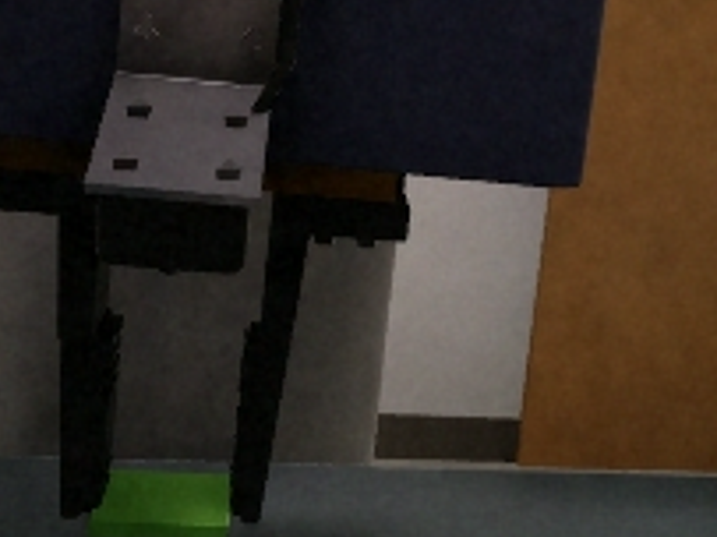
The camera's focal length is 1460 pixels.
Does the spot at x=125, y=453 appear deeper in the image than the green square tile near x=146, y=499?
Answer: yes
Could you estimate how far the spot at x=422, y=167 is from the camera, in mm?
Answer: 279 millimetres
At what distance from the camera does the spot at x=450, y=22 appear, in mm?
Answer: 273 millimetres
